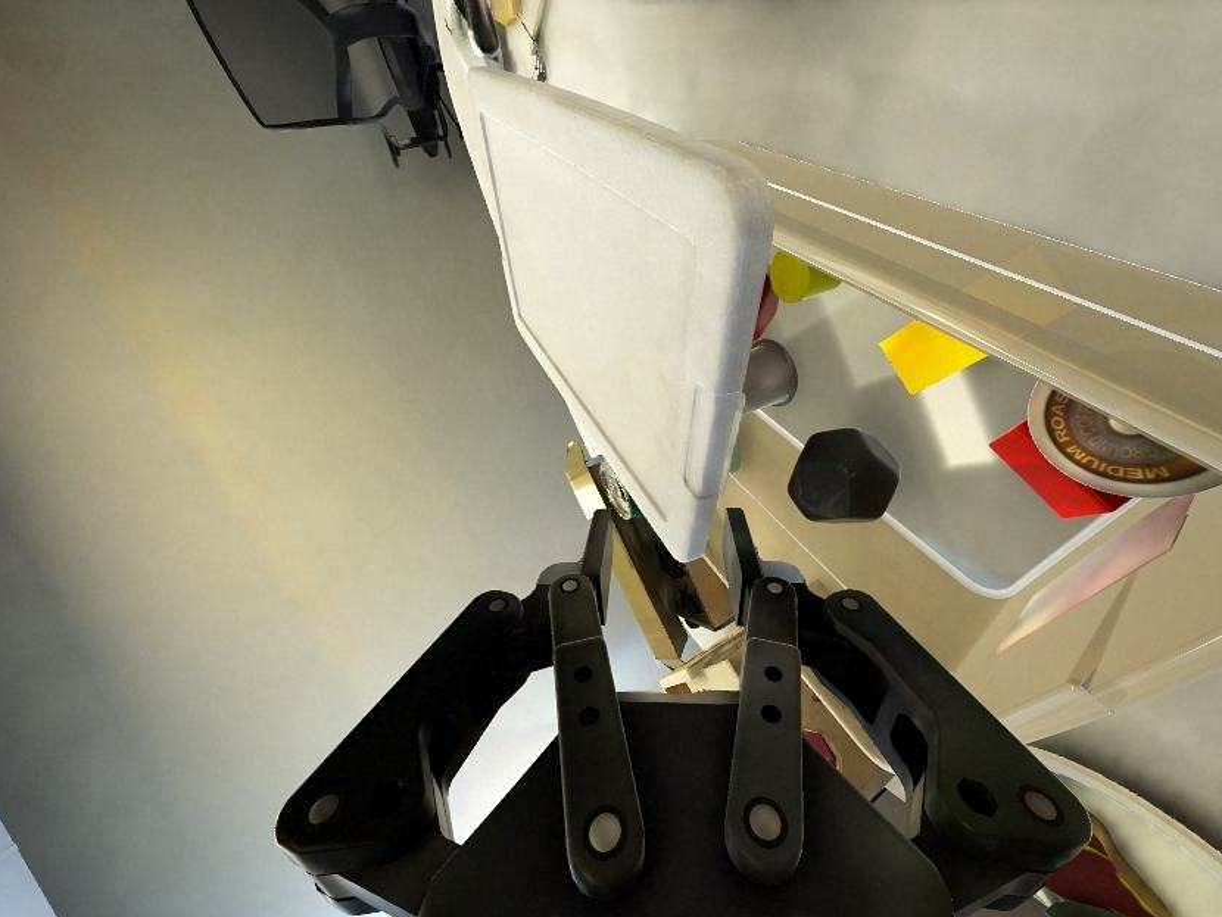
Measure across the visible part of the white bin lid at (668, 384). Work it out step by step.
True size ≈ 20.4 cm
Edges: (612, 105), (703, 554)
Size in pixels = √((703 - 612)² + (554 - 105)²) = 458 px
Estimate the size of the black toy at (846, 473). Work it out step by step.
True size ≈ 5.8 cm
Edges: (823, 522), (867, 432)
Size in pixels = √((867 - 823)² + (522 - 432)²) = 100 px
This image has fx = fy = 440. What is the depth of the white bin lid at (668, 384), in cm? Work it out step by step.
Distance from the camera = focal length · true size / size in pixels = 440 · 20.4 / 458 = 19.6 cm
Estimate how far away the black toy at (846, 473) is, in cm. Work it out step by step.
Distance from the camera = focal length · true size / size in pixels = 440 · 5.8 / 100 = 25.5 cm
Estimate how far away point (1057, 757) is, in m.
0.23
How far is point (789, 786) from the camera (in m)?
0.07
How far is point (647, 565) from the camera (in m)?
0.62
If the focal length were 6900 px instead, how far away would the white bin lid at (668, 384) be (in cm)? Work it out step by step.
Distance from the camera = focal length · true size / size in pixels = 6900 · 20.4 / 458 = 307.3 cm
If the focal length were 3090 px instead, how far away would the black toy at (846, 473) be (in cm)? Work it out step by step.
Distance from the camera = focal length · true size / size in pixels = 3090 · 5.8 / 100 = 179.2 cm
